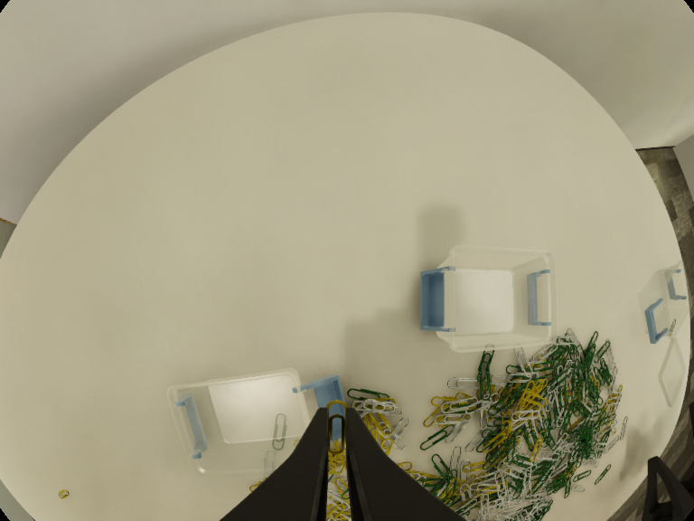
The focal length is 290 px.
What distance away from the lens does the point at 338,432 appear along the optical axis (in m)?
0.150

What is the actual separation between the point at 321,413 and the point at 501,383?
0.159 meters

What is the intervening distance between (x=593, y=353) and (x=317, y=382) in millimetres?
238

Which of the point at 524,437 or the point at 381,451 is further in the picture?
the point at 524,437

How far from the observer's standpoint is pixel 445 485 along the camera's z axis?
165 mm

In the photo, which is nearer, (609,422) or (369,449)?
(369,449)

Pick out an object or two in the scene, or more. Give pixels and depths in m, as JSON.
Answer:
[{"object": "yellow clip", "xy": [339, 416], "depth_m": 0.095}, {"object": "clear box", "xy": [661, 297], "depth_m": 0.166}]

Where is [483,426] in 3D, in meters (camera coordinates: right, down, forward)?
(0.102, 0.123, 0.177)

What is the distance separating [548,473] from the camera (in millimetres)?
170

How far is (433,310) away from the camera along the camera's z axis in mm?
177

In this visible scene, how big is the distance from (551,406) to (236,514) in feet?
0.813

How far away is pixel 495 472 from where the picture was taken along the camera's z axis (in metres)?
0.168

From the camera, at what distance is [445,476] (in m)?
0.167

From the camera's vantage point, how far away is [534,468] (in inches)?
6.71

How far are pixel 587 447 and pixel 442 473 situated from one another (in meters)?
0.158

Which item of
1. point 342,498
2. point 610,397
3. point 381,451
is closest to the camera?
point 381,451

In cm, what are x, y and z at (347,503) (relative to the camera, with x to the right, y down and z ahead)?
(0.0, 17.5, 16.1)

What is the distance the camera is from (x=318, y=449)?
64 millimetres
